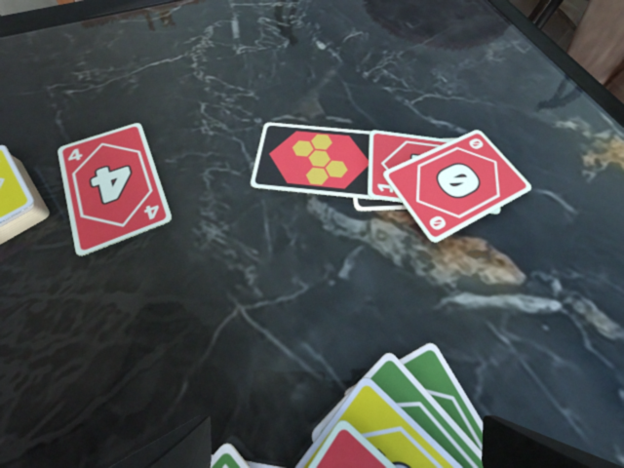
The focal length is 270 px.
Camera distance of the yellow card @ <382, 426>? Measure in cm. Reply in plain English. I'd say 12.7 centimeters.
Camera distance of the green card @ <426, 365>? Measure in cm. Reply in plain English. I'd say 14.1 centimeters.
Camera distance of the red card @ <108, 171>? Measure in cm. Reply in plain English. I'd say 18.0 centimeters.
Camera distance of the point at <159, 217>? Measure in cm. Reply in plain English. I'd say 16.9 centimeters.
